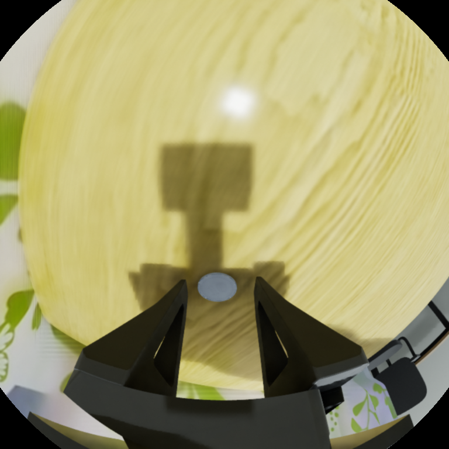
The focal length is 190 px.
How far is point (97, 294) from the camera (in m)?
0.129
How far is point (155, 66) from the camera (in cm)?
6.6
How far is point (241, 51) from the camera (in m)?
0.064
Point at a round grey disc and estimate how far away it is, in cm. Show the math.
Position in the image: (212, 287)
Opposite edges: (197, 287), (236, 287)
Apparent span = 236 - 197 = 39 px
Actual span ≈ 2.5 cm
Distance = focal length * actual span / apparent span = 190 * 2.5 / 39 = 12.2 cm
